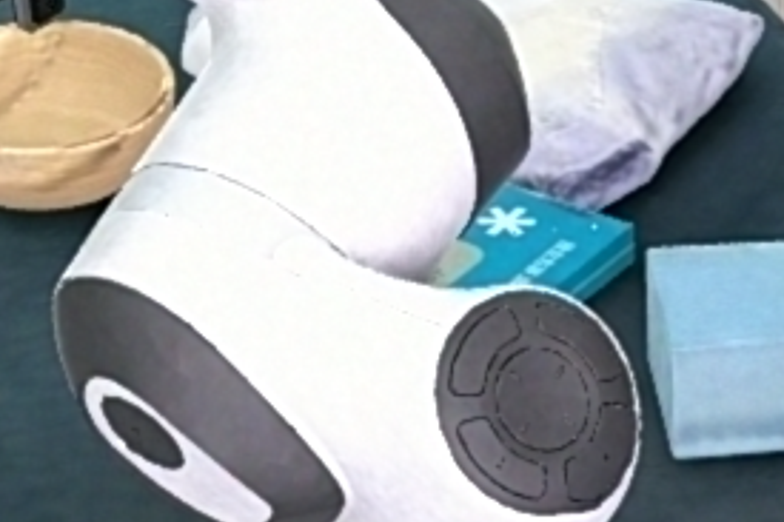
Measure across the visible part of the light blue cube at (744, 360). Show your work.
Actual size: about 9.1 cm
Edges: (739, 242), (749, 453)
Apparent size = sqrt((749 - 739)^2 + (453 - 242)^2) = 211 px
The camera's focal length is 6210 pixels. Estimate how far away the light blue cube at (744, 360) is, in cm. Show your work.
Depth = focal length * actual size / apparent size = 6210 * 9.1 / 211 = 267.8 cm
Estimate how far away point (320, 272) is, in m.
1.887
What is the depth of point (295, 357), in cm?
187.8
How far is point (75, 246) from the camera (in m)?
2.704
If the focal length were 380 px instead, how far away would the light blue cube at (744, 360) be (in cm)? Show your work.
Depth = focal length * actual size / apparent size = 380 * 9.1 / 211 = 16.4 cm
